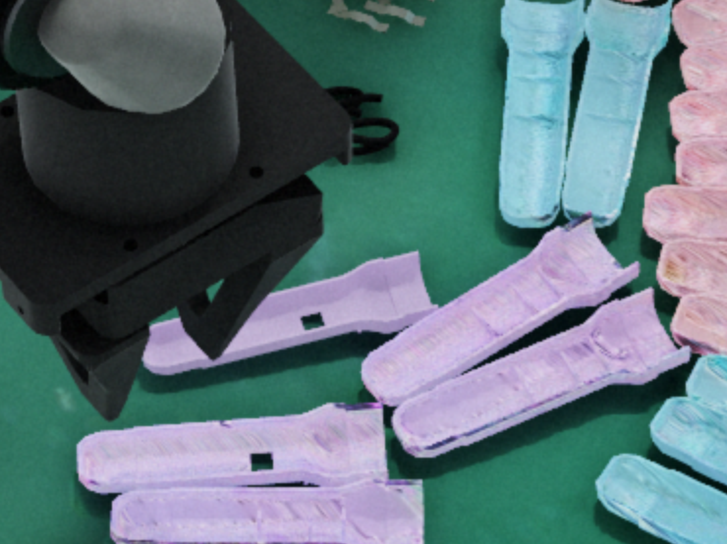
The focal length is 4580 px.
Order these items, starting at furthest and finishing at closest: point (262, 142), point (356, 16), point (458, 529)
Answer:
point (356, 16) → point (458, 529) → point (262, 142)

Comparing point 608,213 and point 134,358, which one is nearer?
point 134,358

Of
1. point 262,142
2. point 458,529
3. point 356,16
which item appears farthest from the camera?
point 356,16

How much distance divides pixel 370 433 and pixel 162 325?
0.071m

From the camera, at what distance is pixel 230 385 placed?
4.429 ft

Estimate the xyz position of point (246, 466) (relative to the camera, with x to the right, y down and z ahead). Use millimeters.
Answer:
(-34, 56, 1329)

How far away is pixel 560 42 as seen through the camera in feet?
4.683

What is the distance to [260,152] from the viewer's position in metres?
1.198

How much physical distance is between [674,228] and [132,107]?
287 mm

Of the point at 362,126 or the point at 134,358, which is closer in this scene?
the point at 134,358

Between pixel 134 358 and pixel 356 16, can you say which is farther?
pixel 356 16

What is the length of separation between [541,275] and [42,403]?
154 millimetres

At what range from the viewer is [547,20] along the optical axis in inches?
56.35

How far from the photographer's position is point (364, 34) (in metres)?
1.430

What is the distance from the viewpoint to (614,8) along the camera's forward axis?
4.705ft

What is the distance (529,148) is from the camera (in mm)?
1402

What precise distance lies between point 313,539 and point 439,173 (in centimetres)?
14.1

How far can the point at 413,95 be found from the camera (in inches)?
55.76

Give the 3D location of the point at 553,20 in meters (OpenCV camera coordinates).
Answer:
(0.059, -0.079, 1.431)

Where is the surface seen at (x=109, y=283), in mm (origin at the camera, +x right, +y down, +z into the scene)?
(-65, 3, 1177)

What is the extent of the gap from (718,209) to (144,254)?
266 mm

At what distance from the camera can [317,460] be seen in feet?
4.367

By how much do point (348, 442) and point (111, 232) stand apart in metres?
0.175
